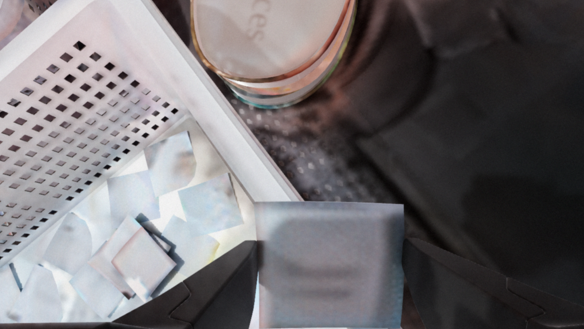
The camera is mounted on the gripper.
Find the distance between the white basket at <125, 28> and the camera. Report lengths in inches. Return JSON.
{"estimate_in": 8.8}
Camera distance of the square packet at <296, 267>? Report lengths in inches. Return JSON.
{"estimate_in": 4.2}
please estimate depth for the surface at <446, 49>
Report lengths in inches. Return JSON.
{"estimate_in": 10.7}
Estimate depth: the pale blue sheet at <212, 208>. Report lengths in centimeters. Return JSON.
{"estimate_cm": 29.0}
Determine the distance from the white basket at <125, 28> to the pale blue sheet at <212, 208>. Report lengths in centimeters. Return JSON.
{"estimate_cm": 15.4}
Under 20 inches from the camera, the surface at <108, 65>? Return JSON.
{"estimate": true}
